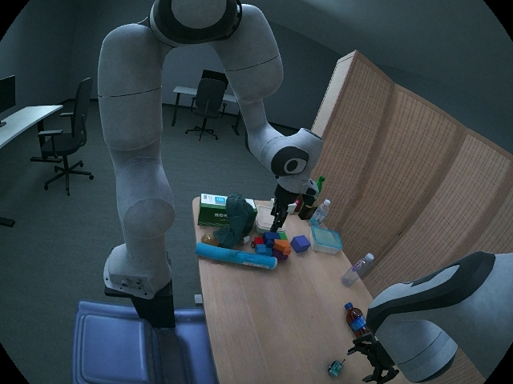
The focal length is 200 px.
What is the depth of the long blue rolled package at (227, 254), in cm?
70.7
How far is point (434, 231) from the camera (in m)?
1.040
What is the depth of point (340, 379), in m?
0.401
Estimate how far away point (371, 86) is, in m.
1.019
